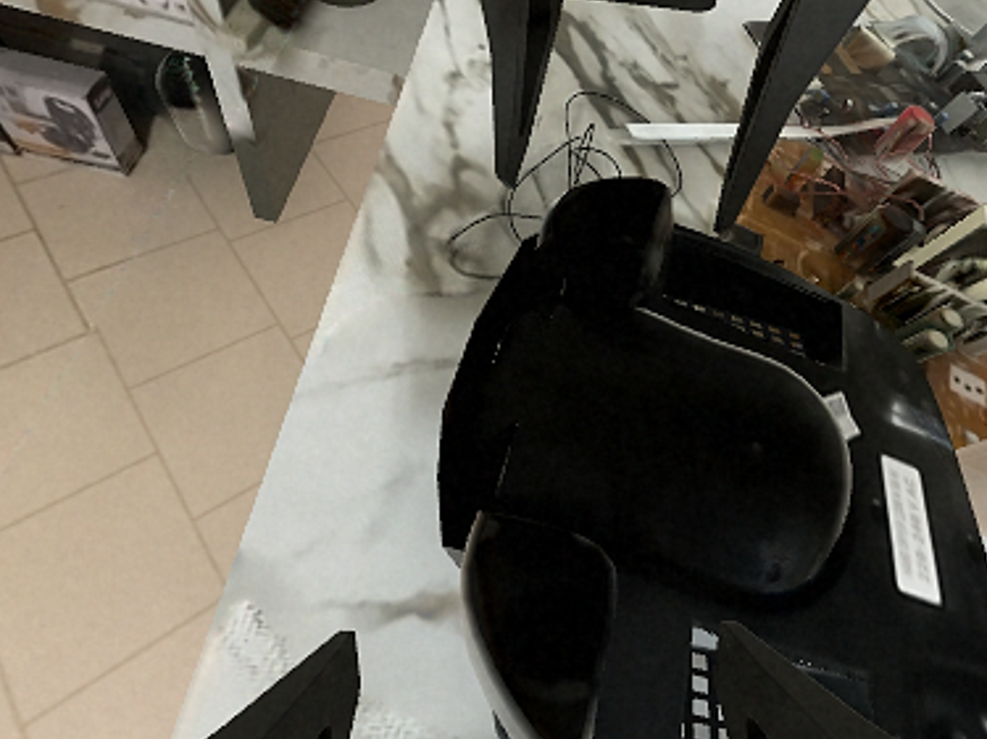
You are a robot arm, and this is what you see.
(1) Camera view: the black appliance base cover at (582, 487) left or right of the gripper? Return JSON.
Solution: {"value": "right"}
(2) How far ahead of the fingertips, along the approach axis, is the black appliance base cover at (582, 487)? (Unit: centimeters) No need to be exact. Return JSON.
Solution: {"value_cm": 4}
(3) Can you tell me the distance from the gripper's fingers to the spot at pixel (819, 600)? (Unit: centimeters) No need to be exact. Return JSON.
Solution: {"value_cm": 9}
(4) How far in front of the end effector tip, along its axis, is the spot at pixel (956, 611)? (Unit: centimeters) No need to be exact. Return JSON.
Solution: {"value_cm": 5}
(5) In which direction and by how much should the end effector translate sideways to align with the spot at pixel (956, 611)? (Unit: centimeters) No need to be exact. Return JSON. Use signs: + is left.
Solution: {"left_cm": -13}
